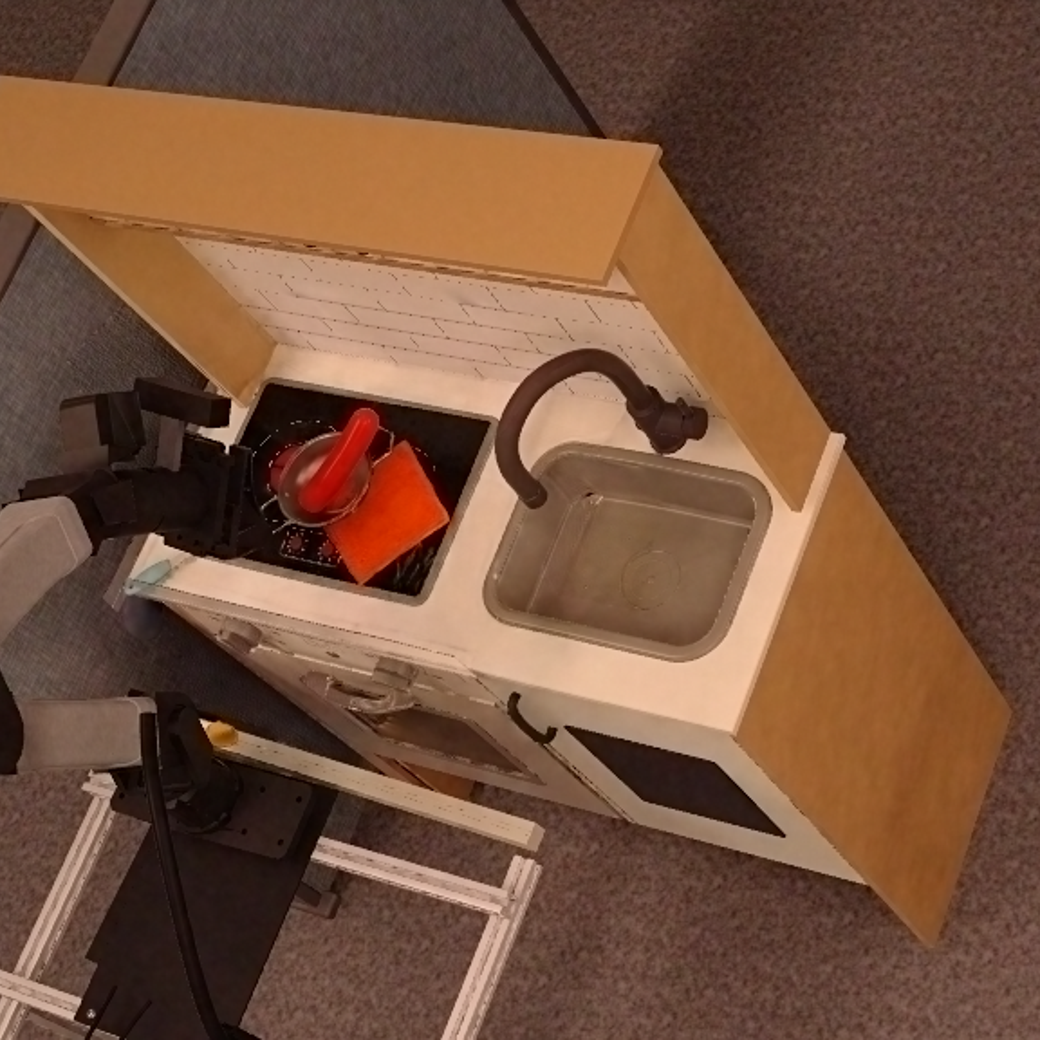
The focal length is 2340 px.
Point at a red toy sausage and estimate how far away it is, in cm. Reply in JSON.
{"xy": [318, 492], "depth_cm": 214.0}
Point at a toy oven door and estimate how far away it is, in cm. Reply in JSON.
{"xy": [399, 723], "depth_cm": 238.0}
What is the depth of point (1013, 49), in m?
2.941
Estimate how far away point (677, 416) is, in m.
2.015
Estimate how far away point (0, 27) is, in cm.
370.6
